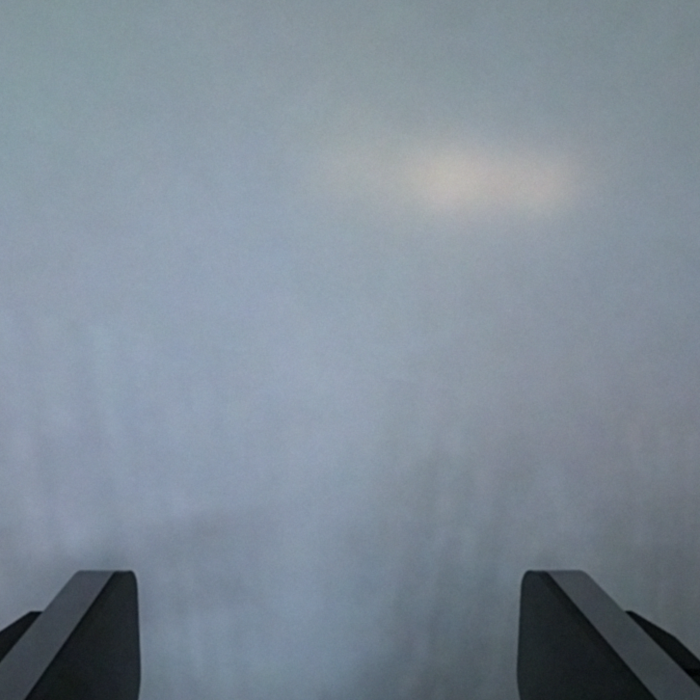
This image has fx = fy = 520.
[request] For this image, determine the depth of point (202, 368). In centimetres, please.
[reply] 10.6
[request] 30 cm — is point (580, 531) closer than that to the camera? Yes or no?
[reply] Yes
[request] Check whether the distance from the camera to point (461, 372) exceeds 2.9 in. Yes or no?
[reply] Yes
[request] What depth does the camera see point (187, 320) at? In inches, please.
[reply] 4.1
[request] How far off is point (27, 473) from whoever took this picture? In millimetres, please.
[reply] 97
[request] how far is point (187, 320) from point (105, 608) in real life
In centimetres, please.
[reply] 5.7
